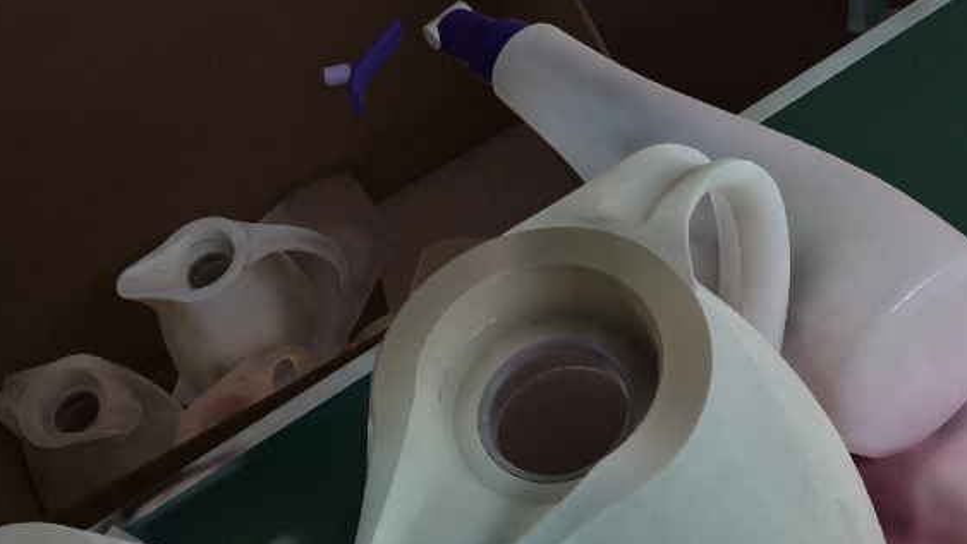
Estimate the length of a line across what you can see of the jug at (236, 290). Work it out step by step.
Actual size ≈ 16.8 cm
Endpoints: (165, 344), (315, 231)
Apparent size = sqrt((315 - 165)^2 + (344 - 231)^2) = 188 px
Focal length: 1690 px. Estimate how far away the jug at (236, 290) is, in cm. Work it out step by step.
Depth = focal length * actual size / apparent size = 1690 * 16.8 / 188 = 151.0 cm
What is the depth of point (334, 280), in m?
1.537
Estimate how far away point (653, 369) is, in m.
0.445
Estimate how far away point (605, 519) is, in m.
0.402
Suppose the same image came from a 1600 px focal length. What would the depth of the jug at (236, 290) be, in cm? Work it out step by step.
Depth = focal length * actual size / apparent size = 1600 * 16.8 / 188 = 143.0 cm
